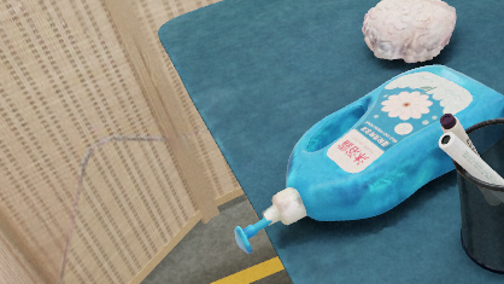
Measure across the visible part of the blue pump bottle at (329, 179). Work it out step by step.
Actual size ≈ 29.2 cm
Opposite edges: (235, 235), (488, 87)
Size in the image = √((488 - 235)² + (235 - 87)²) = 293 px
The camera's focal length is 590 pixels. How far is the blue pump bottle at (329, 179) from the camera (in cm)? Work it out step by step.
Depth = focal length · actual size / size in the image = 590 · 29.2 / 293 = 58.8 cm
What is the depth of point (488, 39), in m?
0.795
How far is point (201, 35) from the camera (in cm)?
97.3
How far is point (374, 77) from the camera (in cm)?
77.2
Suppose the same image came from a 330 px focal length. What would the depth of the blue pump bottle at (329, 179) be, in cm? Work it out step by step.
Depth = focal length · actual size / size in the image = 330 · 29.2 / 293 = 32.9 cm
